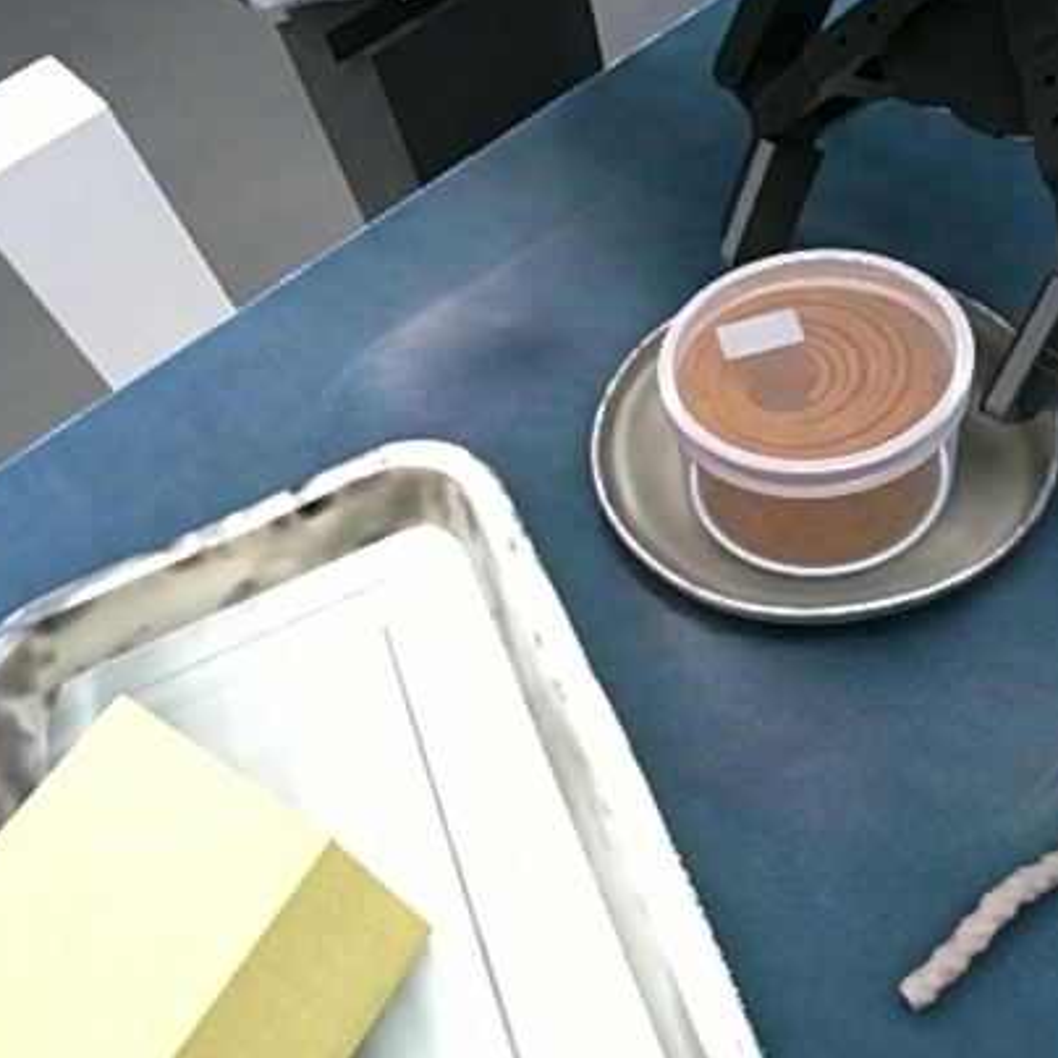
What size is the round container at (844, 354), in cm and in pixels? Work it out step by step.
Physical size ≈ 9.3 cm
Edges: (815, 252), (815, 576)
Apparent size = 576 − 252 = 324 px
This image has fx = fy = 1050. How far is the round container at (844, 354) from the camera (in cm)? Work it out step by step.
Depth = focal length × physical size ÷ apparent size = 1050 × 9.3 ÷ 324 = 30.1 cm
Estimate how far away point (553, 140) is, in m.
0.460
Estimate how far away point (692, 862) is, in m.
0.261
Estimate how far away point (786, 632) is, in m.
0.292
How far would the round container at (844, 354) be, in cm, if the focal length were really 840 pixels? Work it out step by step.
Depth = focal length × physical size ÷ apparent size = 840 × 9.3 ÷ 324 = 24.1 cm
